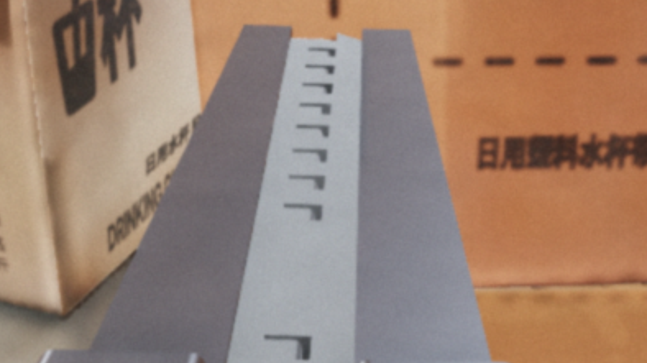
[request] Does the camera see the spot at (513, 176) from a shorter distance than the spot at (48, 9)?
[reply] yes
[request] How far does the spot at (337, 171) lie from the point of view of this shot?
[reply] 7.3cm
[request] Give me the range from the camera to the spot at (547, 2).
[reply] 20.1cm
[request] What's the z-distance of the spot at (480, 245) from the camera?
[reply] 22.1cm
